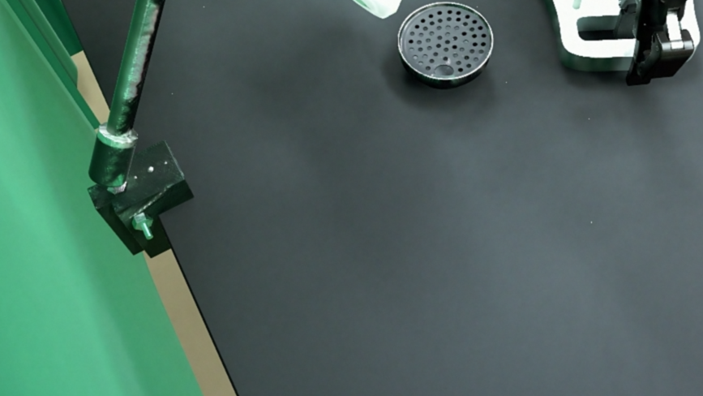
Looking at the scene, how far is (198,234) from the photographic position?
0.749m

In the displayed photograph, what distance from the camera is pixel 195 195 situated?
2.515 feet

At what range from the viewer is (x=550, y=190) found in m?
0.743

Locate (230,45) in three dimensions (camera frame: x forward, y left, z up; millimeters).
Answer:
(839, 121, 153)

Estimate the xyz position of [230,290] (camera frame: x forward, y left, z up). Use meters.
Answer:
(0.723, 0.105, -0.080)

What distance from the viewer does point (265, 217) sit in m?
0.752

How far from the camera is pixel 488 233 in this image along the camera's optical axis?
28.71 inches

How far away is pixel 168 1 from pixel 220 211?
0.836ft

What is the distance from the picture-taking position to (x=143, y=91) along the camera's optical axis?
822 mm

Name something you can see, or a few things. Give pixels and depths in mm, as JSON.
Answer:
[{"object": "black jointed arm holder", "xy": [113, 160], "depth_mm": 685}, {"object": "black round disc", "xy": [440, 58], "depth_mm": 773}]

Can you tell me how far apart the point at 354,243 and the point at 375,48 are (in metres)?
0.210

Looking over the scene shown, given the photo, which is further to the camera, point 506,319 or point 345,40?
point 345,40

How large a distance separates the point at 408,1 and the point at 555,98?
0.183 metres

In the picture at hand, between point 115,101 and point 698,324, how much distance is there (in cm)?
50.6

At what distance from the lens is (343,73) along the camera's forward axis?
814 mm

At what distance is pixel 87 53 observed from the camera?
847 mm

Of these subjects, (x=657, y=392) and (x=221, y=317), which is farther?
(x=221, y=317)

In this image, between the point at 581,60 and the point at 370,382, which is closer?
the point at 370,382
